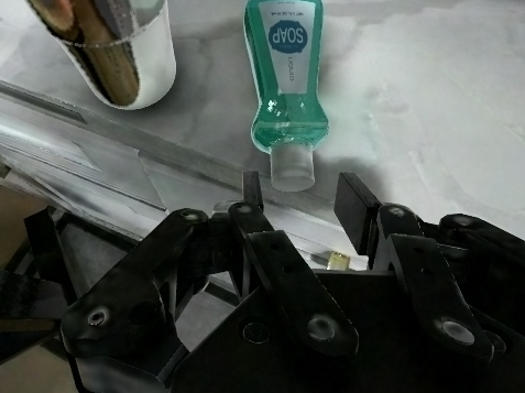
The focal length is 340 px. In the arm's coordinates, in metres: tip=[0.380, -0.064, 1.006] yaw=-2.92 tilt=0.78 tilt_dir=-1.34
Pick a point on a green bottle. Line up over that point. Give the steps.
Green bottle: pixel (282, 19)
Going straight down, the gripper lands at: (240, 297)
Error right in the image ≈ -0.001 m
Error up in the image ≈ 0.113 m
Image right, in the arm's axes = (cos(yaw), sin(yaw)) = (cos(-2.92), sin(-2.92)) = (-0.976, -0.220)
Image up, in the arm's axes = (-sin(yaw), cos(yaw)) = (0.220, -0.976)
Move = error right × image right + error up × image up = -0.001 × (-0.976, -0.220) + 0.113 × (0.220, -0.976) = (0.026, -0.110) m
Goal = tip + move = (0.380, -0.064) + (0.026, -0.110) = (0.406, -0.174) m
Length of the move = √(0.026² + (-0.110)²) = 0.113 m
Lined up already (within 0.02 m)? 0.113 ≥ 0.02, so no
